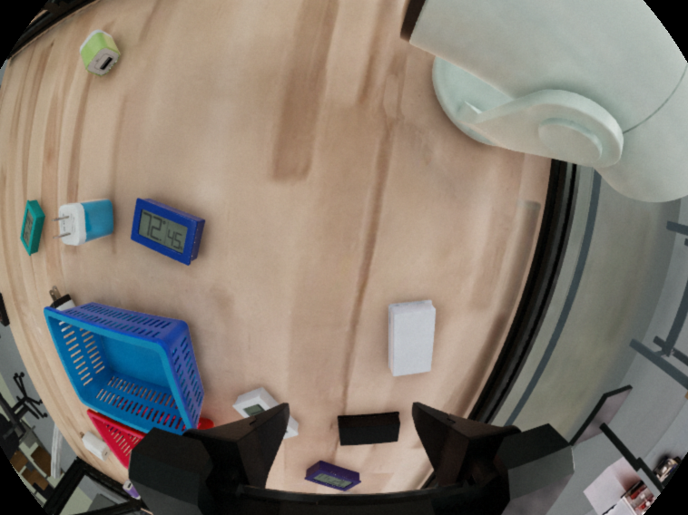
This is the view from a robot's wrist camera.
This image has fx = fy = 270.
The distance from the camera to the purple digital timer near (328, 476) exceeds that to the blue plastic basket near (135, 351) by 33 mm.
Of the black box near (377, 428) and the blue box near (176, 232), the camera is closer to the blue box.
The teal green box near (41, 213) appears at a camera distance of 157 mm.
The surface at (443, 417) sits 119 mm from the camera.
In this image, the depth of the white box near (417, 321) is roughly 179 mm.
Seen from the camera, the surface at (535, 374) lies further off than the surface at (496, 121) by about 1052 mm.
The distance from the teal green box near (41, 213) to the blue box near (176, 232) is 214 mm.
